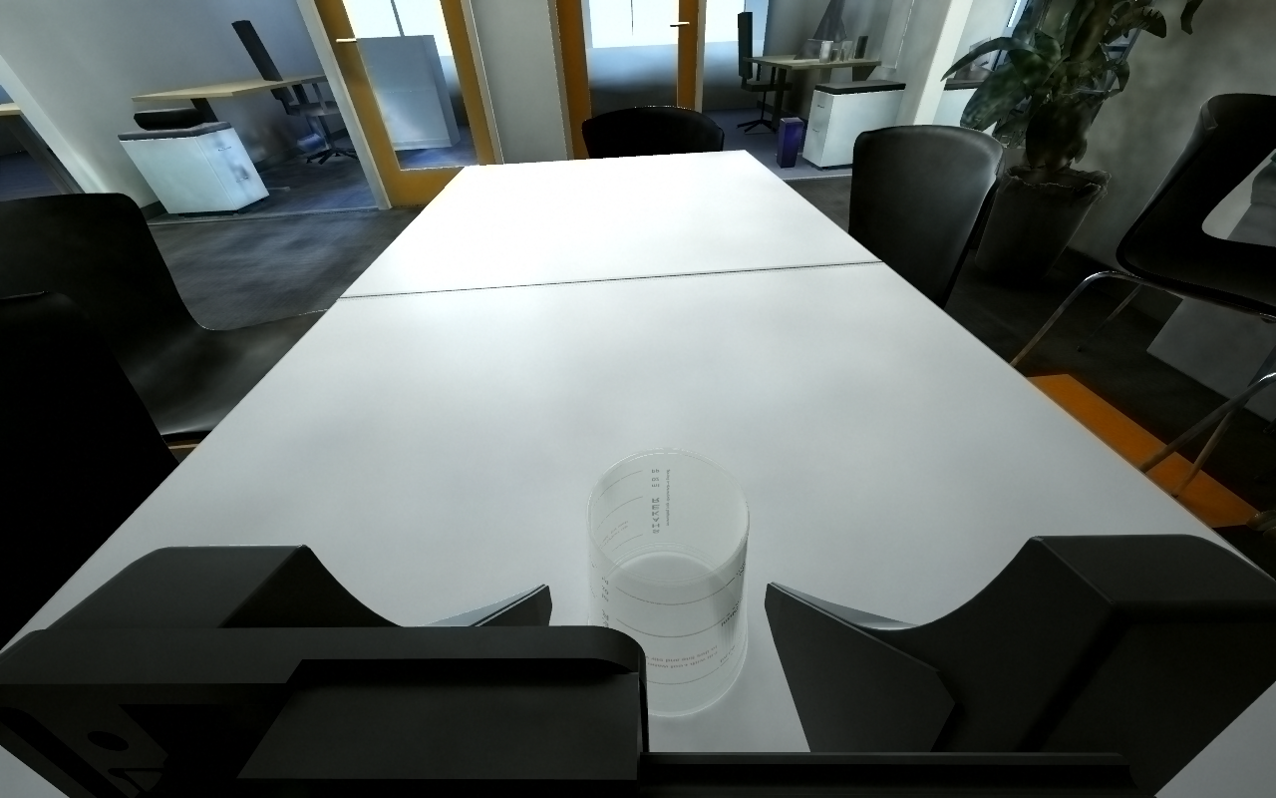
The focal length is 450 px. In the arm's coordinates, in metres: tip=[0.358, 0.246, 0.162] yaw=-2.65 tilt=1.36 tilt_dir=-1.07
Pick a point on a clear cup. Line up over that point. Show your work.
Clear cup: pixel (647, 551)
Spot straight below the gripper: (658, 671)
Error right in the image ~ -0.003 m
Error up in the image ~ 0.019 m
Image right, in the arm's axes = (cos(yaw), sin(yaw)) = (cos(-2.65), sin(-2.65)) = (-0.882, -0.472)
Image up, in the arm's axes = (-sin(yaw), cos(yaw)) = (0.472, -0.882)
Move = error right * image right + error up * image up = -0.003 * (-0.882, -0.472) + 0.019 * (0.472, -0.882) = (0.012, -0.015) m
New position = tip + move = (0.358, 0.246) + (0.012, -0.015) = (0.370, 0.231) m
Length of the move = sqrt(0.012**2 + (-0.015)**2) = 0.019 m
Lined up already (within 0.02 m)? 0.019 < 0.02, so yes
